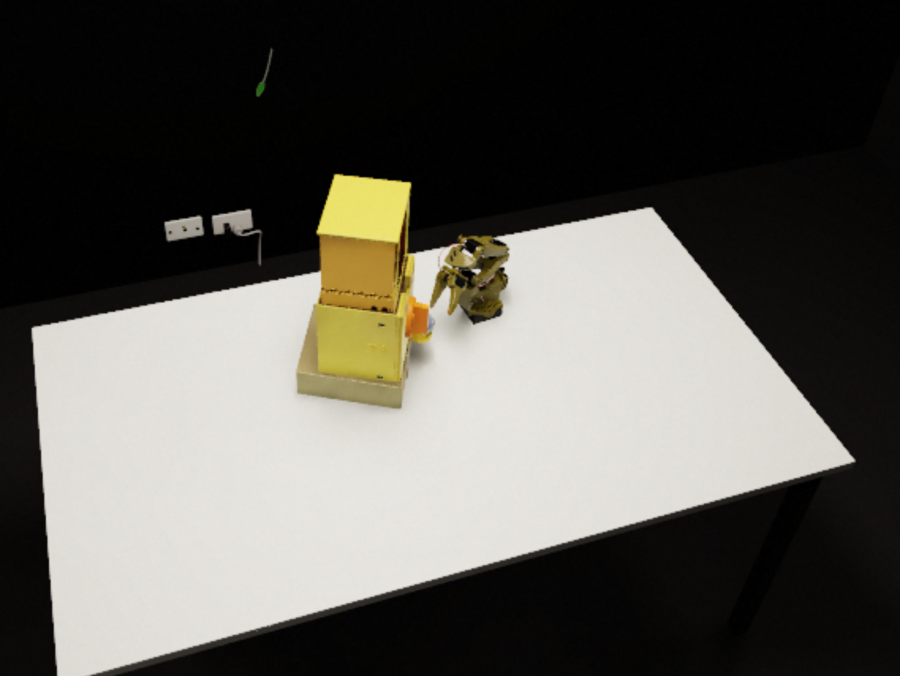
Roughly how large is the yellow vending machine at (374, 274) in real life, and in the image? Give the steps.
True size ≈ 44.0 cm
Endpoints: (374, 179), (374, 379)
Size in pixels = 379 - 179 = 200 px
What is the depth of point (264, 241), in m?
3.685
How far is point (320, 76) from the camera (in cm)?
331.7
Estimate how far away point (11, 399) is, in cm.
320.7
